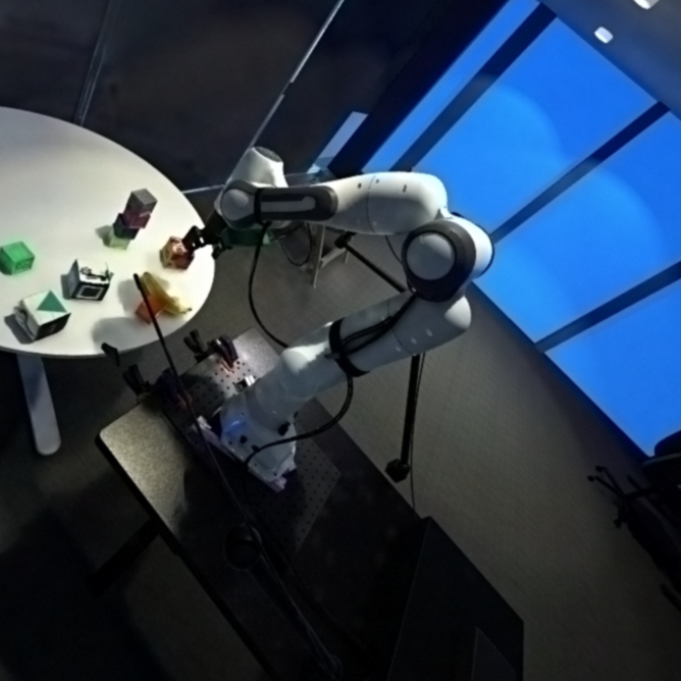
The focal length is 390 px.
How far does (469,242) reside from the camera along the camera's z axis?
22.66 inches

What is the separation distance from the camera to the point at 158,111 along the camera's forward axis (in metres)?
1.75

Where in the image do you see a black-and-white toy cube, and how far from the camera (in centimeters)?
(94, 284), 90.8 centimeters

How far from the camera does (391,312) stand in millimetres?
695

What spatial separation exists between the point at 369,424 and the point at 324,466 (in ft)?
4.98

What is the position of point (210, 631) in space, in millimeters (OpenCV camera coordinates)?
(-480, 993, 1491)

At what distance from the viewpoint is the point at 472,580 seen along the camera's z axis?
1.23 meters

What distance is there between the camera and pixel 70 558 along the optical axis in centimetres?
128.0

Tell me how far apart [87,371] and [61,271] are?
788 millimetres

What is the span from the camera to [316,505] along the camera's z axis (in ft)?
3.60

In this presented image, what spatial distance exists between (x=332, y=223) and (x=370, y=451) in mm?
2046

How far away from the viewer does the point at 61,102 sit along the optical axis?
1329 millimetres

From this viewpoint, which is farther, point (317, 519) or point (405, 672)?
point (317, 519)

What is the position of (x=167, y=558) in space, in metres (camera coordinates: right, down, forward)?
(-0.653, 0.776, 1.491)

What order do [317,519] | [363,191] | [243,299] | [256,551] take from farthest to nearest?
1. [243,299]
2. [317,519]
3. [363,191]
4. [256,551]

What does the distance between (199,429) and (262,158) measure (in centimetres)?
58.3

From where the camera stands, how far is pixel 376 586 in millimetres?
1118

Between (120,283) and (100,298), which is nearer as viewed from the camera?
(100,298)
